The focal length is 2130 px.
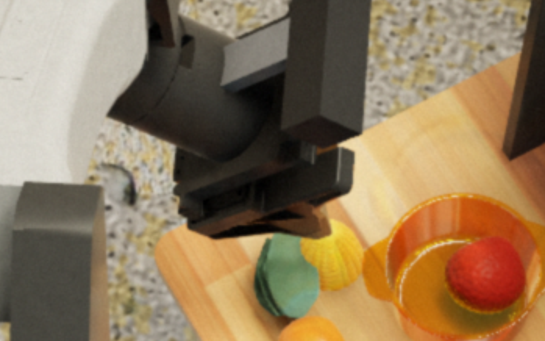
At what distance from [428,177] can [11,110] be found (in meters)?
0.467

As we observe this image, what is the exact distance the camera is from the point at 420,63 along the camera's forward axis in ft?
5.996

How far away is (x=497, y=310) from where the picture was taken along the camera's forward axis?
3.637 feet

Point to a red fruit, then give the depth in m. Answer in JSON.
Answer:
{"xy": [472, 268], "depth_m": 1.096}

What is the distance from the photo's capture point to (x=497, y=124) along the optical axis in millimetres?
1186

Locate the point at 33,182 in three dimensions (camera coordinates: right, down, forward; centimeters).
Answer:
(-7.8, 0.4, 69.4)

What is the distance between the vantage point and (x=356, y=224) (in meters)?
1.159

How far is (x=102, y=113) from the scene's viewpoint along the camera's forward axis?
0.821m

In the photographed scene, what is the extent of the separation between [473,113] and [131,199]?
631 millimetres

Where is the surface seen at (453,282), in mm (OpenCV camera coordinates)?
(94, 58, 1101)

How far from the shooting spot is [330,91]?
2.993 feet

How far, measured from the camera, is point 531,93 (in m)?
1.117

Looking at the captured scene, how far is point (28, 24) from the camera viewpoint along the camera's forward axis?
793 mm
